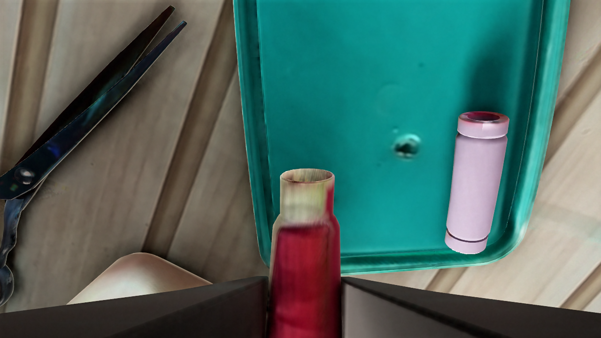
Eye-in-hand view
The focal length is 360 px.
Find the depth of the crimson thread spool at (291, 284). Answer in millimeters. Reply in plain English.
In camera coordinates, the crimson thread spool at (291, 284) has a depth of 55 millimeters.

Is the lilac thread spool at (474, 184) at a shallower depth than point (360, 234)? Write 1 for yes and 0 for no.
1

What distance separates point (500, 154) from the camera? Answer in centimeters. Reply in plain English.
Measured from the camera, point (500, 154) is 10.4 centimeters away.

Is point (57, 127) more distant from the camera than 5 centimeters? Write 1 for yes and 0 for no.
1

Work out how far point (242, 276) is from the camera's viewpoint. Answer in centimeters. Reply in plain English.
The z-distance from the camera to point (242, 276) is 15.0 centimeters.

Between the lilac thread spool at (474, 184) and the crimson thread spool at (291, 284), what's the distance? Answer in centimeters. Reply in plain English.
The lilac thread spool at (474, 184) and the crimson thread spool at (291, 284) are 7.5 centimeters apart.

